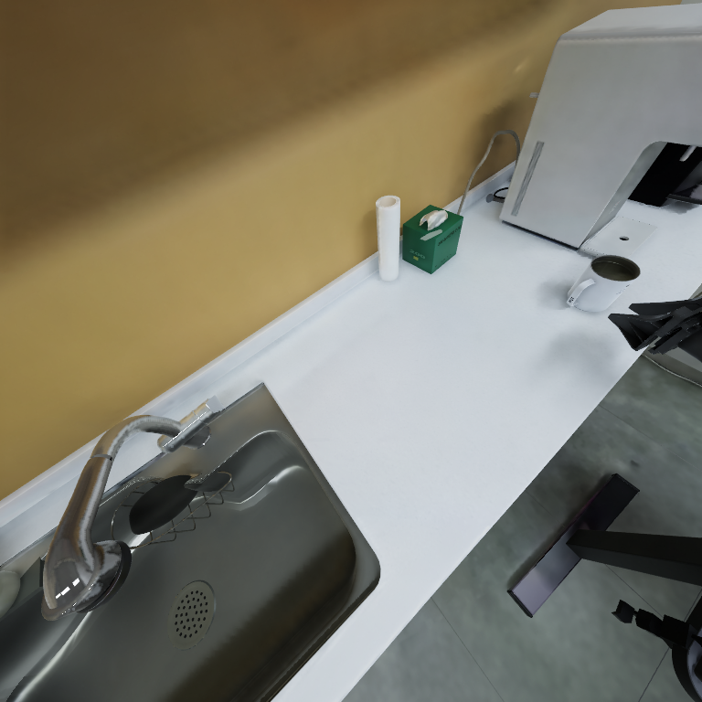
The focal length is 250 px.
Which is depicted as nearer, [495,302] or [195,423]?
[195,423]

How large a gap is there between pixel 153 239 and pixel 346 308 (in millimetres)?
441

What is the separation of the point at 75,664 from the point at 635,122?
1.621m

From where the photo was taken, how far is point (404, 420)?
525mm

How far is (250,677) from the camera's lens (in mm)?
493

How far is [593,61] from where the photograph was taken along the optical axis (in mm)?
484

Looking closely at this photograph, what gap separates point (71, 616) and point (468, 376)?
105.7 cm

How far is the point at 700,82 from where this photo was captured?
41.4 cm

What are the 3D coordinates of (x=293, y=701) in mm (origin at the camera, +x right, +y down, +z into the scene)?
(-78, 476, 344)

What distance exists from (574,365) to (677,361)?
4.433 ft

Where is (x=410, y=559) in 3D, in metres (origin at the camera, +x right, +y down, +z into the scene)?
(0.095, 0.333, 0.404)

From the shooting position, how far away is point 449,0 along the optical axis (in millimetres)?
469

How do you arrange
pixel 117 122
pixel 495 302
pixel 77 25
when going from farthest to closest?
pixel 495 302 → pixel 117 122 → pixel 77 25

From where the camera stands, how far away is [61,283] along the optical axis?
0.380 m

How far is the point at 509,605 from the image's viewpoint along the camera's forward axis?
37.10 inches

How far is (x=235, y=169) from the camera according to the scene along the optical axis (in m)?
0.426

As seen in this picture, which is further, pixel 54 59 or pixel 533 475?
pixel 533 475
